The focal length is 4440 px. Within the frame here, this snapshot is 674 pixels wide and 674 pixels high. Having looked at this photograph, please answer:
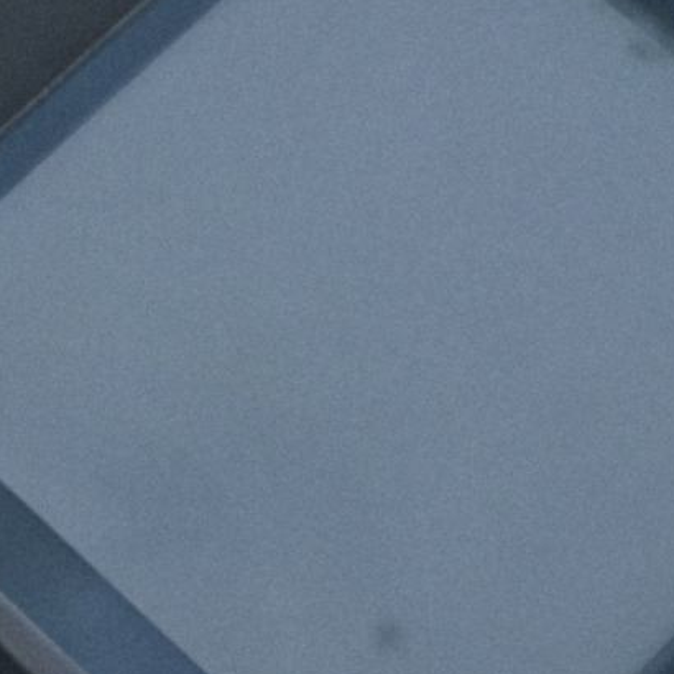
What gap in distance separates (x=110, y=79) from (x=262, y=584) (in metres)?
0.067

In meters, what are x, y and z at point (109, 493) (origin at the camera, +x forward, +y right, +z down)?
(0.520, -0.027, 0.018)

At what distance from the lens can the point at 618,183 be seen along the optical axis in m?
0.531

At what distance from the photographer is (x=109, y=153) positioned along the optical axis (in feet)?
1.755

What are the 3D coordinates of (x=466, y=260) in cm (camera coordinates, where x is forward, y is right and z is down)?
(52.9, 1.5, -0.9)

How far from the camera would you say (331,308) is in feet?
1.730

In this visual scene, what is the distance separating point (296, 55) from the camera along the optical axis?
53.9 centimetres

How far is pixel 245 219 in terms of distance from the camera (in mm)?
531

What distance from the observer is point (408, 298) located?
527 mm

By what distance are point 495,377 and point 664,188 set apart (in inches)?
1.23

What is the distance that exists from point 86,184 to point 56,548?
4.5 cm

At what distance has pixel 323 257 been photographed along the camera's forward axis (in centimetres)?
52.9

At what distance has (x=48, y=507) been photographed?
52.0 cm

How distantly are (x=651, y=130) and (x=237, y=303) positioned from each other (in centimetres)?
5.4

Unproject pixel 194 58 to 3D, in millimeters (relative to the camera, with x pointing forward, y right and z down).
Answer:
(539, -17, -34)

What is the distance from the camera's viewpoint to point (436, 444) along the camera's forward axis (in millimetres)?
521

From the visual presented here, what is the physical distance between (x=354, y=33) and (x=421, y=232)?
2.7 centimetres
